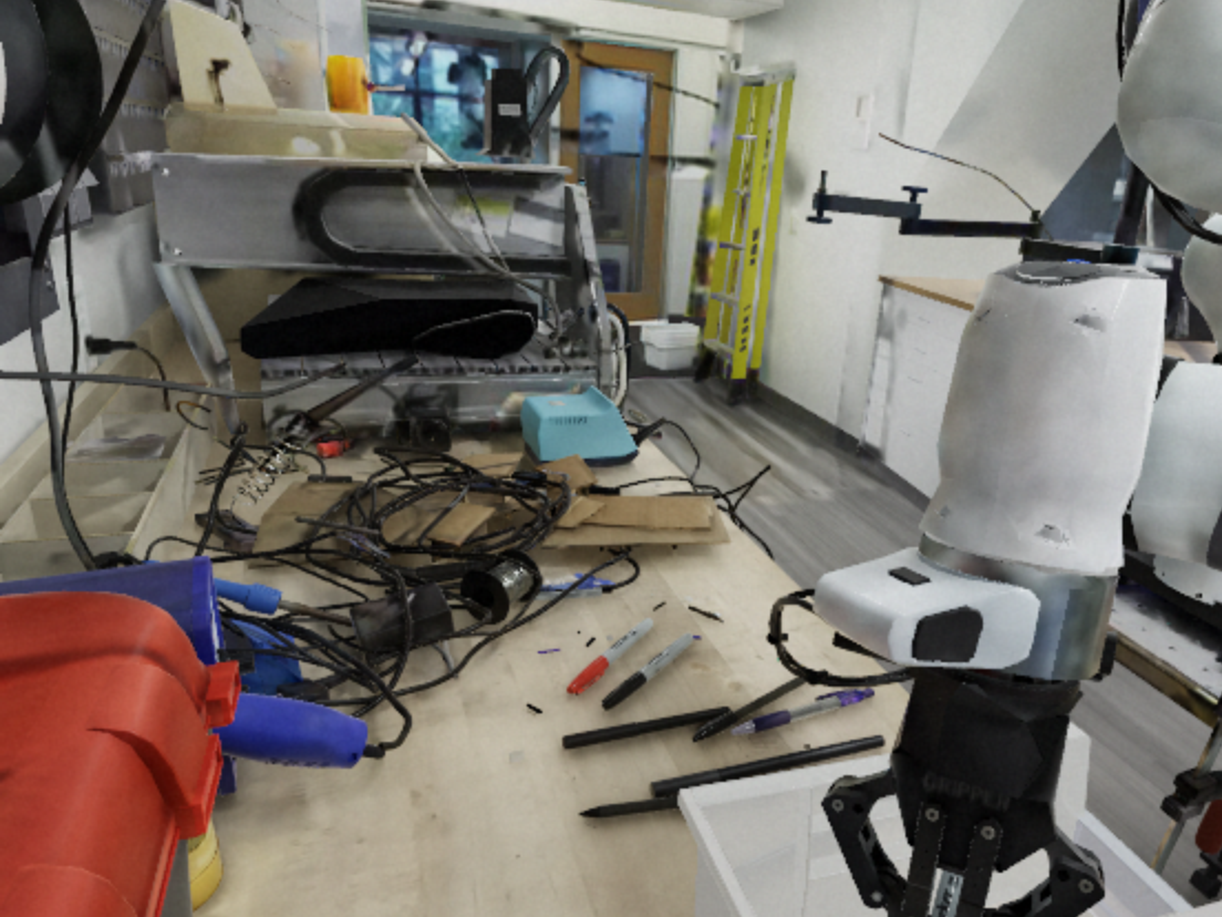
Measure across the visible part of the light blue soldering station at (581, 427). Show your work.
True span ≈ 19.4 cm
Edges: (522, 427), (659, 427)
Span in pixels = 659 − 522 = 137 px
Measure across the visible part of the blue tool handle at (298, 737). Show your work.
True span ≈ 4.2 cm
Edges: (295, 766), (304, 702)
Span in pixels = √((304 − 295)² + (766 − 702)²) = 65 px
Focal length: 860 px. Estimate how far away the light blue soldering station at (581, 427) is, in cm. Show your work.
Depth = focal length × true span / span in pixels = 860 × 19.4 / 137 = 121.8 cm
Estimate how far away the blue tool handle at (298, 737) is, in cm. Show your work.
Depth = focal length × true span / span in pixels = 860 × 4.2 / 65 = 55.6 cm
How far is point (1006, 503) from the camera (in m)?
0.360
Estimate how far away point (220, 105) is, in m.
1.638
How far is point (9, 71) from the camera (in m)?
0.391
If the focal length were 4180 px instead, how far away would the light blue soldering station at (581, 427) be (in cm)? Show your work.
Depth = focal length × true span / span in pixels = 4180 × 19.4 / 137 = 591.9 cm
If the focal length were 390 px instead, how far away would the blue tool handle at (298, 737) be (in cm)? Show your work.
Depth = focal length × true span / span in pixels = 390 × 4.2 / 65 = 25.2 cm
